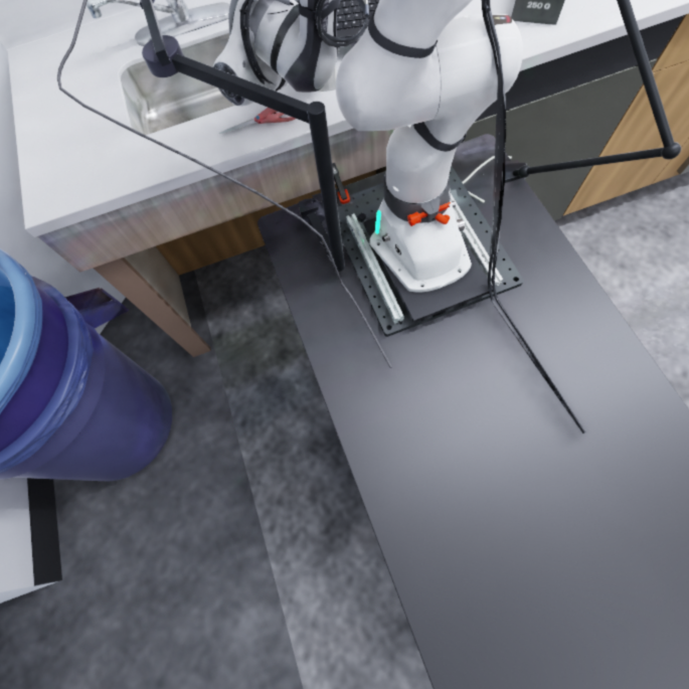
The surface at x=672, y=562 lies at a distance from the surface at x=218, y=466 of about 50.6 inches.
The surface at x=31, y=55 lies at roughly 43.0 inches from the camera.
From the viewpoint, the surface at x=16, y=590 is farther than the surface at x=198, y=154 by approximately 13.6 inches.
From where the picture was taken, the surface at x=672, y=562 is about 27.3 inches away.
The camera sees the surface at x=218, y=466 at a depth of 59.9 inches.
